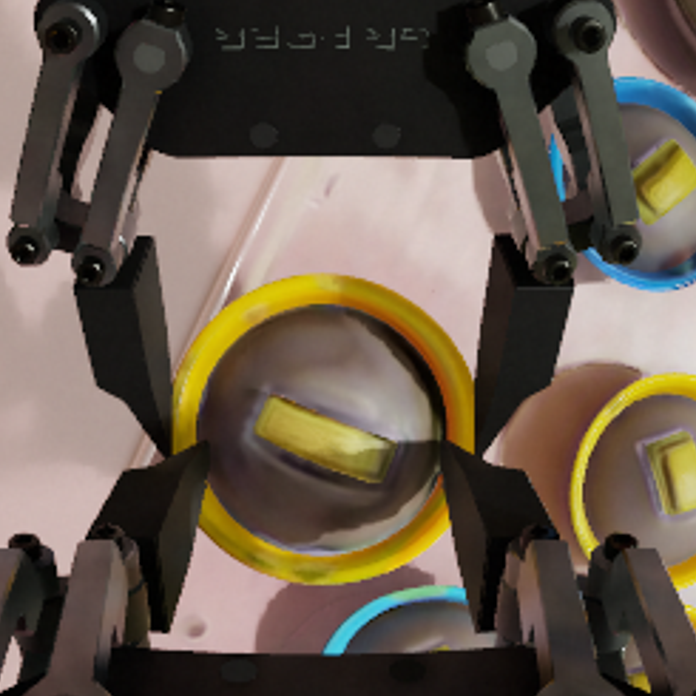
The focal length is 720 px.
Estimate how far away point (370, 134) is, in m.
0.115
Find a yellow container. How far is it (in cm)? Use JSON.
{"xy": [188, 384], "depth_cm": 17.4}
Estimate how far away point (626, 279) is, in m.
0.227
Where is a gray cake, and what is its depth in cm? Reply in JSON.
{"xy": [313, 424], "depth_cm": 15.4}
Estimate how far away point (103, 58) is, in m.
0.107
